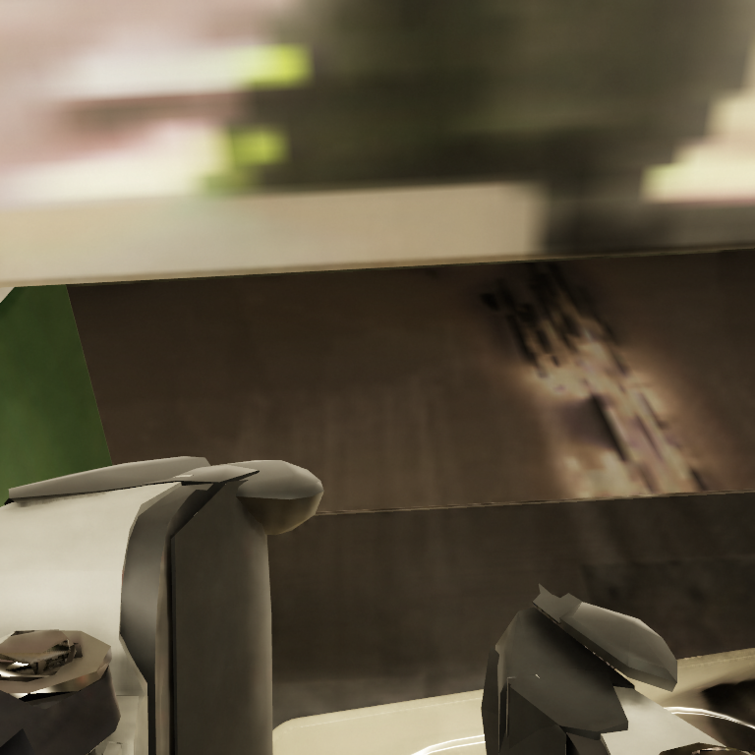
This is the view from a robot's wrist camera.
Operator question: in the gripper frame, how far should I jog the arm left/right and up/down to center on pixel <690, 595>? 0.113 meters to the right and 0.060 meters down
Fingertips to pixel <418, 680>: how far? approximately 0.184 meters
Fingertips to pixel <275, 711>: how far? approximately 0.182 meters
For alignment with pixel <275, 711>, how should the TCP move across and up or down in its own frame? 0.035 meters to the left and 0.085 meters down
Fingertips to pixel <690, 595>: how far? approximately 0.232 meters
